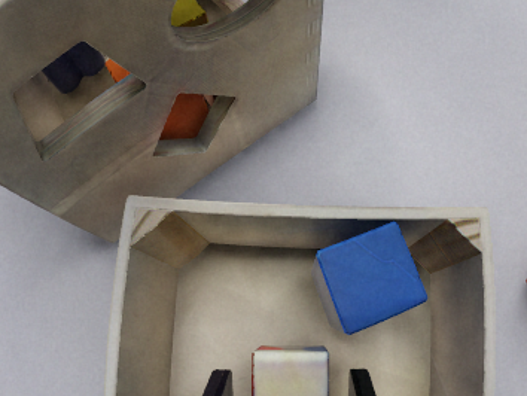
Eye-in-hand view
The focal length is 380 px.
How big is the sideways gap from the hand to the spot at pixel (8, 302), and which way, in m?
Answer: 0.165 meters to the left
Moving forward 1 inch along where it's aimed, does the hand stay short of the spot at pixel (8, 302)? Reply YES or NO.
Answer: YES
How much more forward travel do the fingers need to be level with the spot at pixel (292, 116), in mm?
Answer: 95 millimeters
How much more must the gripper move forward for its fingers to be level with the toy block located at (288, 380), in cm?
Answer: 0.9 centimeters
